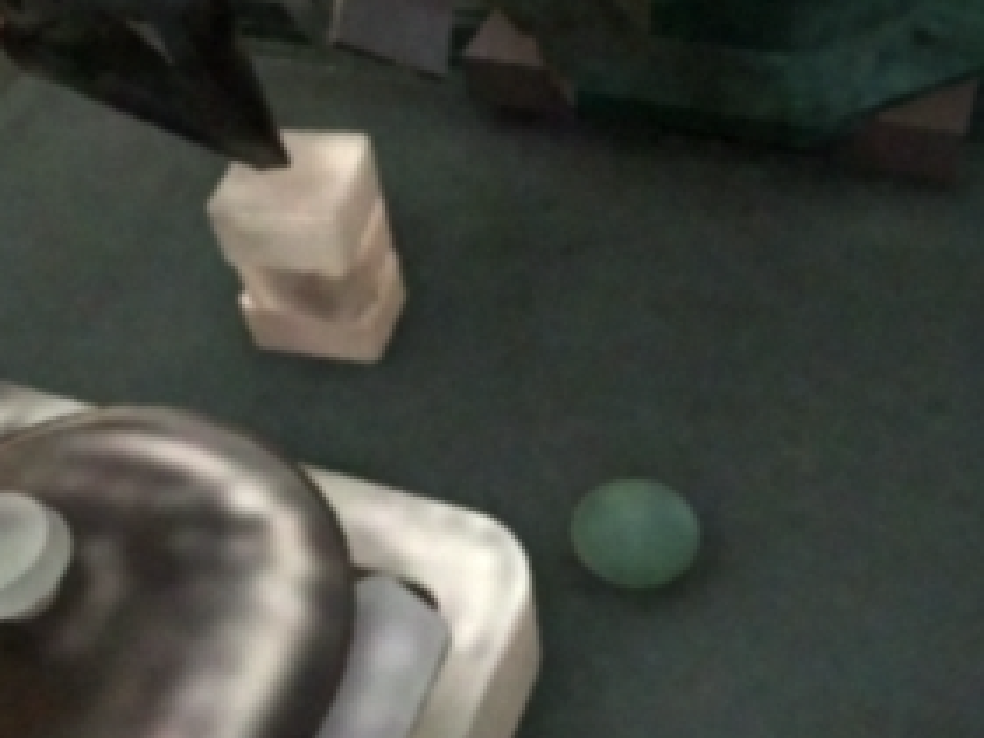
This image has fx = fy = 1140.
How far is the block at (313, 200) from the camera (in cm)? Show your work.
Real span ≈ 4.8 cm
Edge pixels: (210, 195), (374, 204)
Span in the image = √((374 − 210)² + (204 − 195)²) = 164 px
Depth = focal length × real span ÷ span in the image = 1140 × 4.8 ÷ 164 = 33.4 cm
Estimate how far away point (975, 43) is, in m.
0.40
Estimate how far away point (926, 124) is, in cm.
38.5
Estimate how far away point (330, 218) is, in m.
0.33
